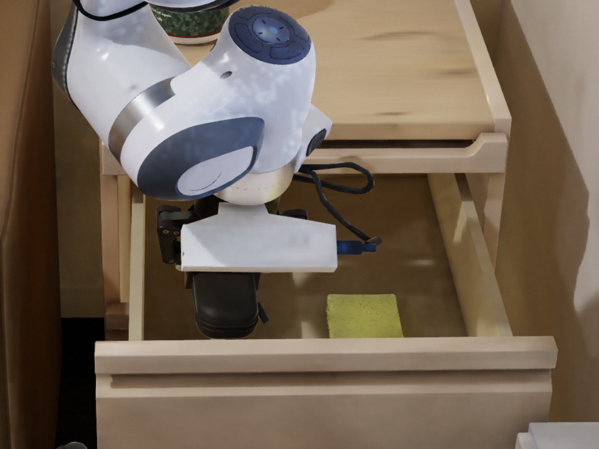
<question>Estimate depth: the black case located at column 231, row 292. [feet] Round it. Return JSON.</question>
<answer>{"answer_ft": 5}</answer>
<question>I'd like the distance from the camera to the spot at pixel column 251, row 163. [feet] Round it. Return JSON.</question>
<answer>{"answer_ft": 5}</answer>
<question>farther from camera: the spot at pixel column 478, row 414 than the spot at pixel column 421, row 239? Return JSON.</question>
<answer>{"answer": false}</answer>
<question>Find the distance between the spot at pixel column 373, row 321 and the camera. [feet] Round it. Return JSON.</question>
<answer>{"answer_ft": 5}</answer>
